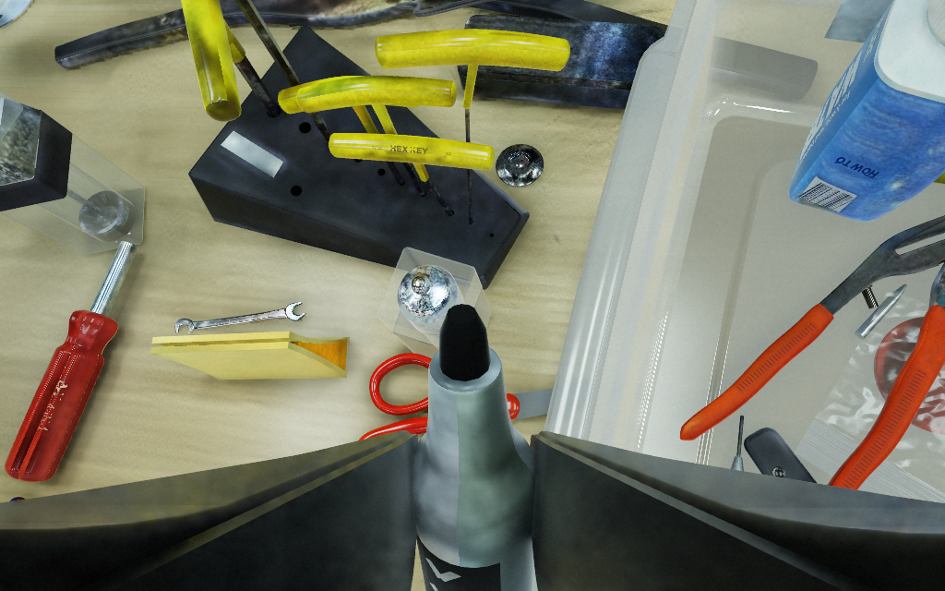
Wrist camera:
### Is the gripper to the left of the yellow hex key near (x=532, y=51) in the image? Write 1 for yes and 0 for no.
1

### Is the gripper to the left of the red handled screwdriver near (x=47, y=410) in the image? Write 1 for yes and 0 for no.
0

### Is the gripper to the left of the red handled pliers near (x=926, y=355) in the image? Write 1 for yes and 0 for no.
1

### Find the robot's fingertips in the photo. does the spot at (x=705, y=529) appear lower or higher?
lower

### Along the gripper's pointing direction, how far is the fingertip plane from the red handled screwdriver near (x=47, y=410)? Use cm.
20.7

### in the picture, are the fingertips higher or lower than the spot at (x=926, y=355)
lower

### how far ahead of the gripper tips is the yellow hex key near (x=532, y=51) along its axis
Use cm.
19.9

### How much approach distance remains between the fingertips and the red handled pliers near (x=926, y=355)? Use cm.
17.8

